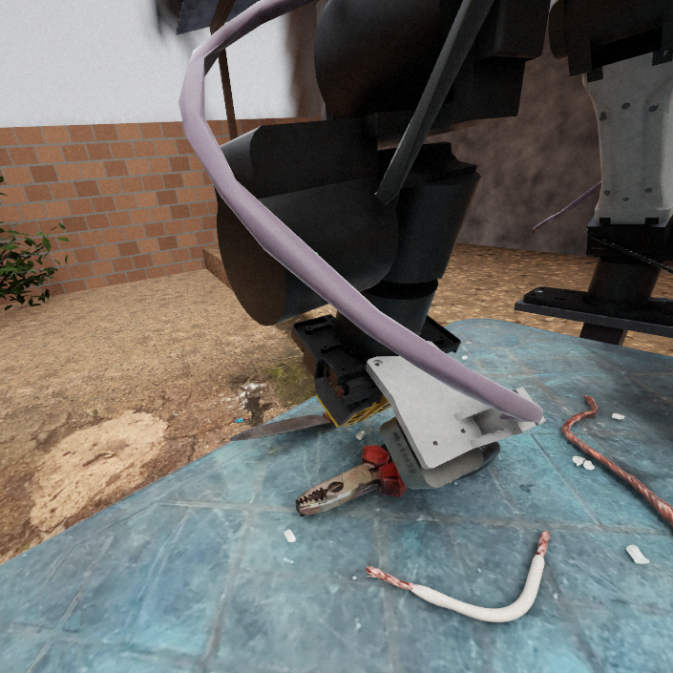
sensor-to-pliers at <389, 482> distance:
9.2 inches
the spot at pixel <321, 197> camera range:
4.8 inches
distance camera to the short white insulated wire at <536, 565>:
7.8 inches
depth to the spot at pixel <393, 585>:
7.3 inches
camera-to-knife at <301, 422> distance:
11.6 inches
